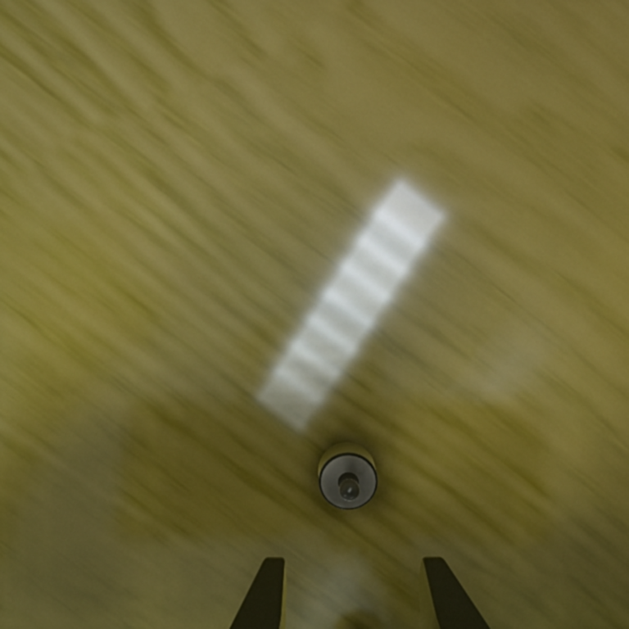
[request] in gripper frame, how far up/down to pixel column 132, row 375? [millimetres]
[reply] Move the gripper 15 millimetres up.
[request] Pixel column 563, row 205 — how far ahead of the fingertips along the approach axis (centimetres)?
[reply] Around 6.4 centimetres to go.
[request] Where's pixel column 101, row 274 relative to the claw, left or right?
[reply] Left, as far as I can tell.
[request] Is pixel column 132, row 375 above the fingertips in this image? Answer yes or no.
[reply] Yes.
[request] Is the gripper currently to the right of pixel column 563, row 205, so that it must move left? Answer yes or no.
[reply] no
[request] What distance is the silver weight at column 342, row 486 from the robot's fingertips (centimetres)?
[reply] Estimated at 2.3 centimetres.
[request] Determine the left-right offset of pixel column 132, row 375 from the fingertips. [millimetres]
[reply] Probably 54 millimetres left.
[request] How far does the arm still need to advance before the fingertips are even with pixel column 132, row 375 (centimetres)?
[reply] Around 4.6 centimetres forward.
